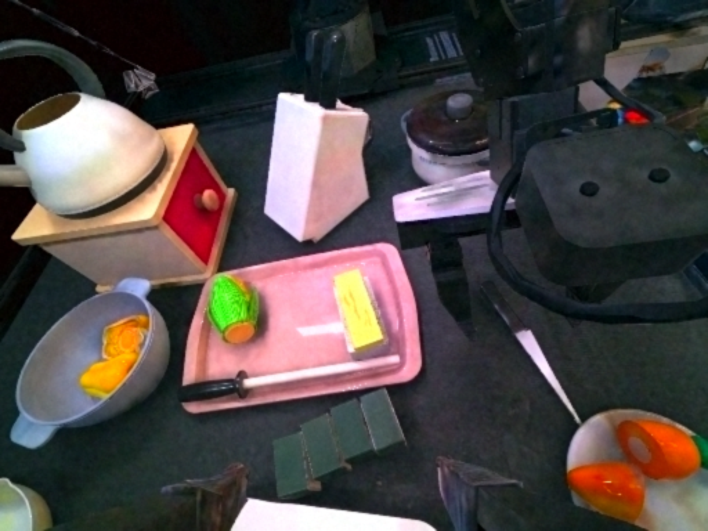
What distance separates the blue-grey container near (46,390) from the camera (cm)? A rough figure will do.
30 centimeters
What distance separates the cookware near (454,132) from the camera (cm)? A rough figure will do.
35 centimeters
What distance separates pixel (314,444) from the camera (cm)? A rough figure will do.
23 centimeters
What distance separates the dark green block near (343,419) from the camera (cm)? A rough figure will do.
24 centimeters
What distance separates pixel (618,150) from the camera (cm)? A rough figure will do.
11 centimeters
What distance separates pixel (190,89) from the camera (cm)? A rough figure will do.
70 centimeters
